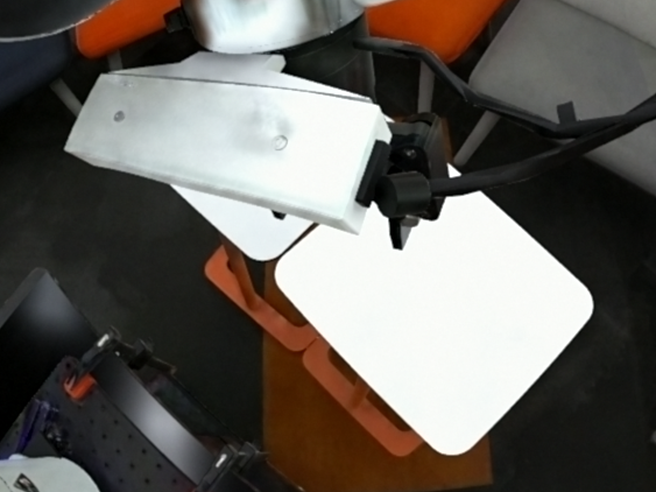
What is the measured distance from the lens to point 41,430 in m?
0.490

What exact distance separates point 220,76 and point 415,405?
0.574 metres

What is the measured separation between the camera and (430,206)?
0.835 feet

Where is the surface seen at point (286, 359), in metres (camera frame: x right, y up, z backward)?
(-0.121, -0.315, -1.295)

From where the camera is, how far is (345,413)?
1.226 metres

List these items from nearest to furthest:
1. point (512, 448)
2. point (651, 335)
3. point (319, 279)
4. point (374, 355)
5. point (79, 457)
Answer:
point (79, 457) < point (374, 355) < point (319, 279) < point (512, 448) < point (651, 335)

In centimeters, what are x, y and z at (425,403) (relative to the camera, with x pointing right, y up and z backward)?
(13.3, -22.5, -63.4)

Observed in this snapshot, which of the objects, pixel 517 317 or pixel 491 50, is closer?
pixel 517 317

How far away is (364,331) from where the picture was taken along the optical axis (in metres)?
0.683

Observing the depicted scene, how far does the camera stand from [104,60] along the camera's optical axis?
1835 mm

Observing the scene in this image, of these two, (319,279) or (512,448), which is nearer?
(319,279)

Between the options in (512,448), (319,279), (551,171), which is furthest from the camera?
(551,171)

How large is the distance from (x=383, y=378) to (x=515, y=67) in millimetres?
916

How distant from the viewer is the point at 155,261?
56.45 inches

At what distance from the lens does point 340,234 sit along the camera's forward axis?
0.747m

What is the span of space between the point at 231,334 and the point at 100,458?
0.832 metres

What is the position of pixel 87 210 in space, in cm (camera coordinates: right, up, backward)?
(-84.8, 11.3, -152.3)

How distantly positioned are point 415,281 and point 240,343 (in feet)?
2.474

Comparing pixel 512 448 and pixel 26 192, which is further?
pixel 26 192

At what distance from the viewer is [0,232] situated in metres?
1.506

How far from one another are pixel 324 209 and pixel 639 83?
1.389 m

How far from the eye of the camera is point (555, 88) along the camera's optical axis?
1.092m

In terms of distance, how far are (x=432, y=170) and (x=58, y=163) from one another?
1784 millimetres
